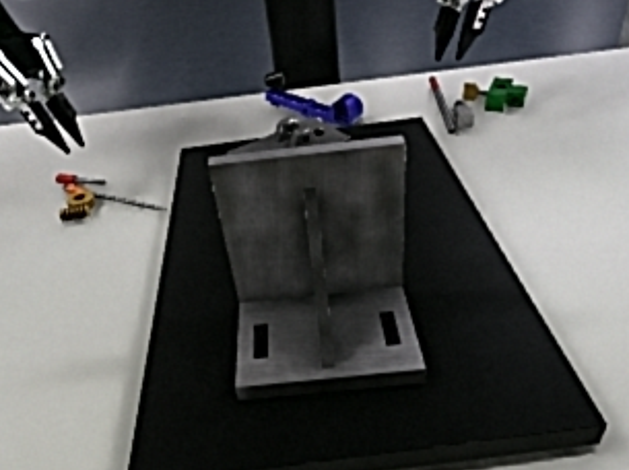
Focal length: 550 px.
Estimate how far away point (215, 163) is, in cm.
33.6
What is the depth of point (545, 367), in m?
0.351
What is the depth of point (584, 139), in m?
0.601
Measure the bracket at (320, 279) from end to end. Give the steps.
Physical size ≈ 15.5 cm
Edge pixels: (306, 146), (333, 391)
Apparent size = √((333 - 306)² + (391 - 146)²) = 246 px
